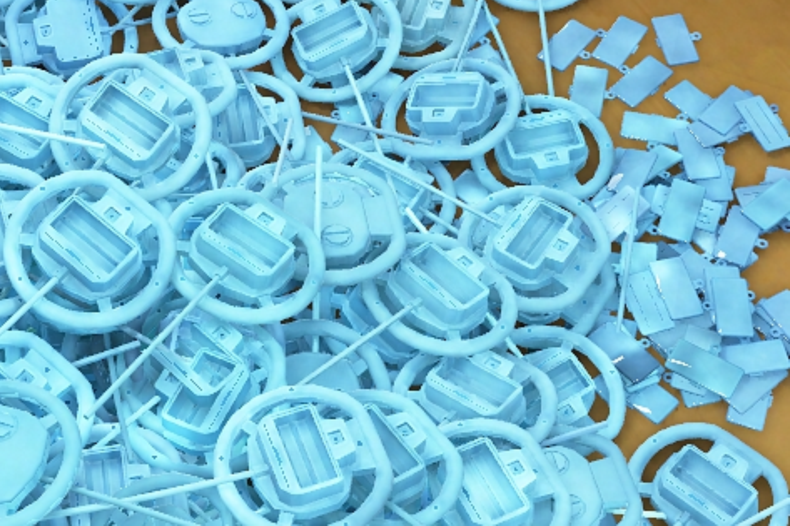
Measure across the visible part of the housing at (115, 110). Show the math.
True size ≈ 10.5 cm
Edges: (68, 79), (200, 166)
Size in pixels = √((200 - 68)² + (166 - 79)²) = 158 px
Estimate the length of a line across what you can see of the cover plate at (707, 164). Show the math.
True size ≈ 3.1 cm
Edges: (681, 154), (724, 154)
Size in pixels = 724 - 681 = 43 px
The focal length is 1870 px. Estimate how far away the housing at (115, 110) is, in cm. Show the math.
Depth = focal length × true size / size in pixels = 1870 × 10.5 / 158 = 124.3 cm
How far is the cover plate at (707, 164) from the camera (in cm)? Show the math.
Depth = focal length × true size / size in pixels = 1870 × 3.1 / 43 = 134.8 cm
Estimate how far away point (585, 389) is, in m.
1.235
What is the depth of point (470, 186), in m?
1.367
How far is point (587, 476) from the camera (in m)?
1.150
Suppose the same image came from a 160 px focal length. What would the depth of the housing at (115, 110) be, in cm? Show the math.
Depth = focal length × true size / size in pixels = 160 × 10.5 / 158 = 10.6 cm
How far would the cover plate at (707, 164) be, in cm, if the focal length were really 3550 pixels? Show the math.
Depth = focal length × true size / size in pixels = 3550 × 3.1 / 43 = 255.9 cm
